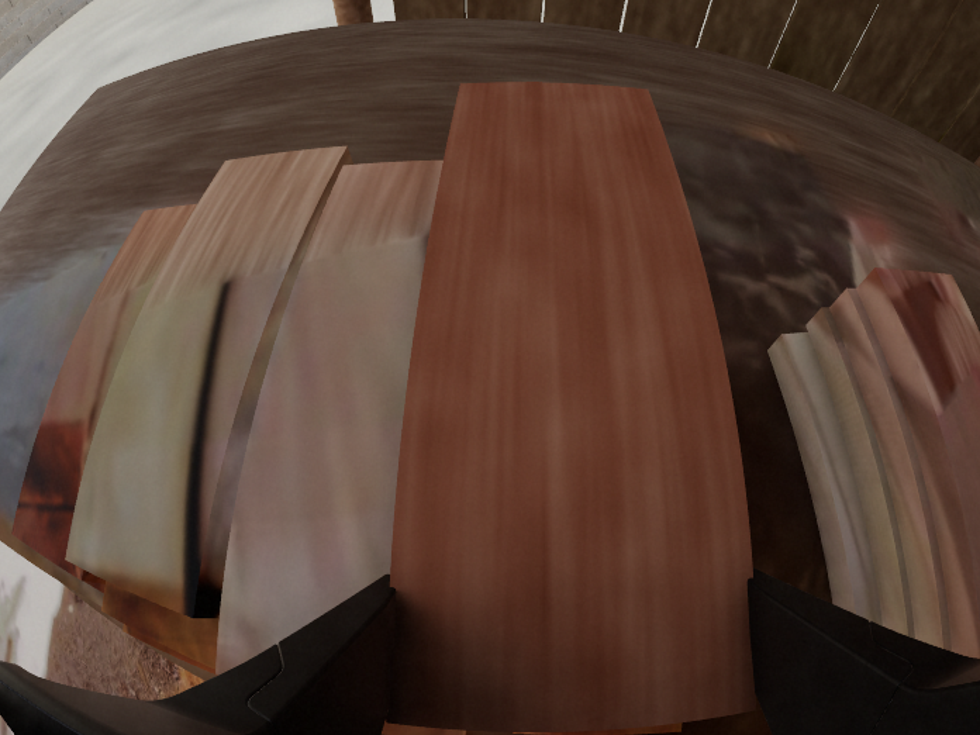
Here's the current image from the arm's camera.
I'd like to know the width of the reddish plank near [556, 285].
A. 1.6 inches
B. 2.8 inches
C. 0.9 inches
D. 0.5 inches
B. 2.8 inches
